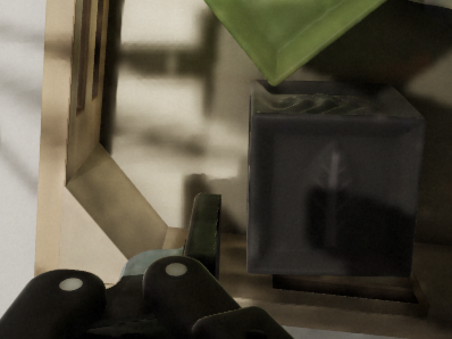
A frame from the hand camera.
**Question:** The gray cube seen at (335, 155) — how wide is it in reality? Give it in cm. Tell me briefly.
**Answer:** Somewhere near 5.4 cm.

